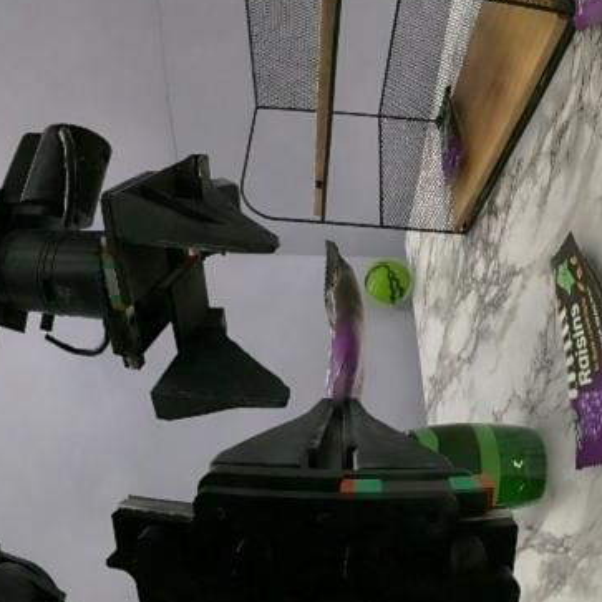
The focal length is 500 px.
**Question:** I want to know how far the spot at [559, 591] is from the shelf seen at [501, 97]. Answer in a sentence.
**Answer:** The distance separating the spot at [559, 591] and the shelf seen at [501, 97] is roughly 379 mm.

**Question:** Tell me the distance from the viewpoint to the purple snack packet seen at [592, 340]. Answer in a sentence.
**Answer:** The purple snack packet seen at [592, 340] lies at roughly 243 mm from the camera.

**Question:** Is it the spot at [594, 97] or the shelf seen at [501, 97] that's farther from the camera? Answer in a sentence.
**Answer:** Of the spot at [594, 97] and the shelf seen at [501, 97], the camera is farther from the shelf seen at [501, 97].

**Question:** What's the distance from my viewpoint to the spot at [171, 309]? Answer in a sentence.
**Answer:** The spot at [171, 309] appears at a camera distance of 303 mm.

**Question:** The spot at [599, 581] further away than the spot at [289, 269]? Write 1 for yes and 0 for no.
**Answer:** 0

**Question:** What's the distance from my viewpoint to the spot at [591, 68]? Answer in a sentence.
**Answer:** Along the camera's viewing axis, the spot at [591, 68] is 248 mm out.

